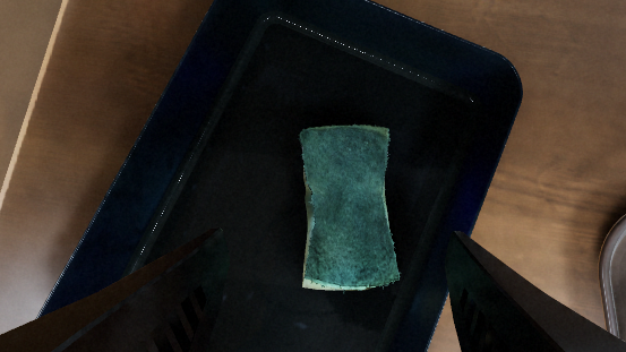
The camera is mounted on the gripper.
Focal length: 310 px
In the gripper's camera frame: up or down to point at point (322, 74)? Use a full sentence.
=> In the wrist camera image, pointing straight at point (322, 74) requires the gripper to move up.
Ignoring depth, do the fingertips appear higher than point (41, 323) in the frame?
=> Yes.
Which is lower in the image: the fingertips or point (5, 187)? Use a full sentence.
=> The fingertips are lower in the image.
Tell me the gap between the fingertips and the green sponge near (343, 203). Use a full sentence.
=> Measured from the fingertips, the green sponge near (343, 203) is 84 millimeters away.
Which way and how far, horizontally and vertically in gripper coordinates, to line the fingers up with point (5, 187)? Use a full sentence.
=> To center point (5, 187) on the tool axis, the gripper moves 229 millimeters left and 43 millimeters down.
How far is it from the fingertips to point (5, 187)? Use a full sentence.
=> The distance from the fingertips to point (5, 187) is 254 millimeters.
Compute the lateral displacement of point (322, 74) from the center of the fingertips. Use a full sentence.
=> For the fingers to line up with point (322, 74), the hand should shift 18 millimeters left.
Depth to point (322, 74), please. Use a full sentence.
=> Along the camera's viewing axis, point (322, 74) is 217 millimeters out.
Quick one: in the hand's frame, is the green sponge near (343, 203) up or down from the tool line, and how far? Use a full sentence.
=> The up/down move of the end effector in its own frame that lines it up with the green sponge near (343, 203) is 37 millimeters down.
